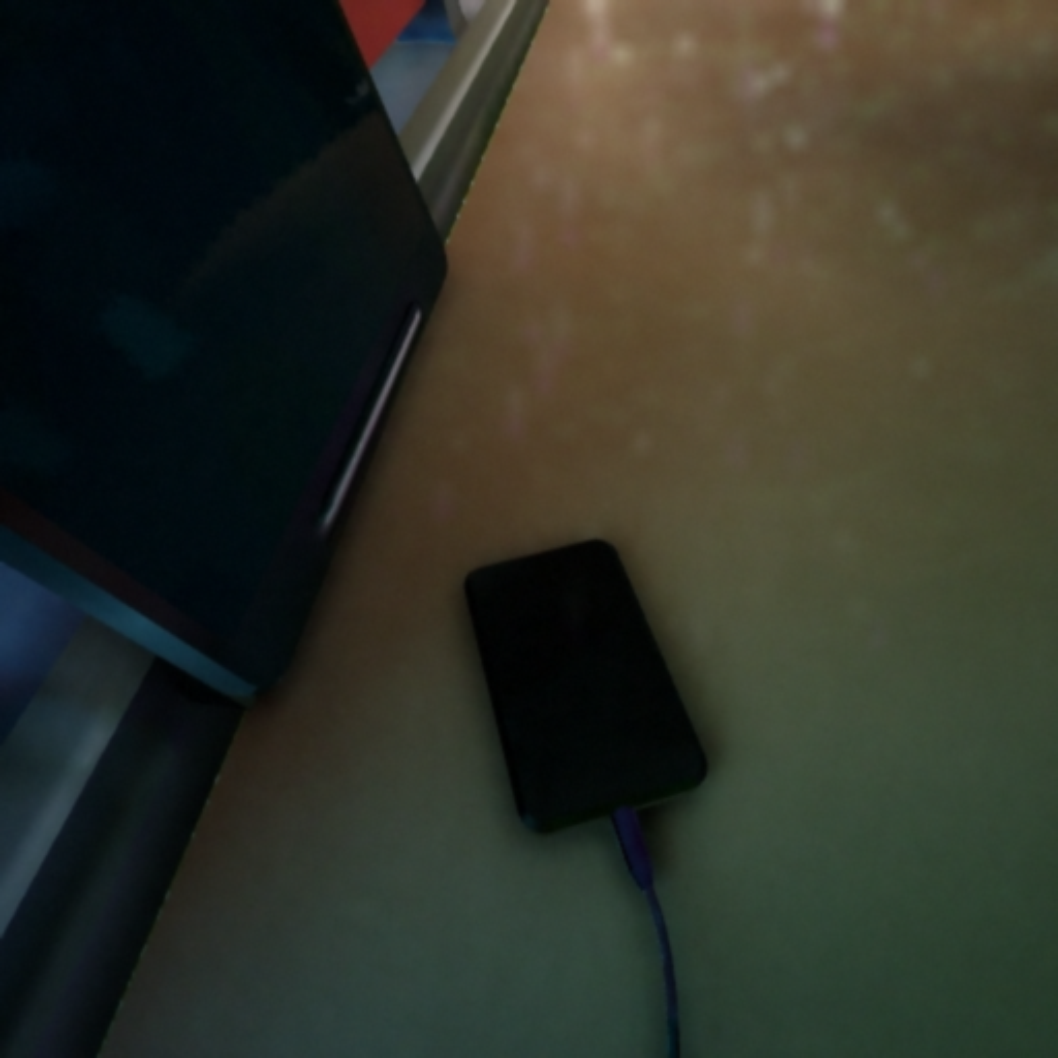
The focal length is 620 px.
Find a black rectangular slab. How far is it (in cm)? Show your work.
Pixel: (587, 670)
Opposite edges: (554, 548), (635, 881)
Span in the image = √((635 - 554)² + (881 - 548)²) = 343 px
Physical span ≈ 12.4 cm
Depth = focal length × physical span / span in the image = 620 × 12.4 / 343 = 22.4 cm
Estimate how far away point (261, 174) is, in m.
0.246
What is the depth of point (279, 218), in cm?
25.5
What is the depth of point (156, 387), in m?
0.195
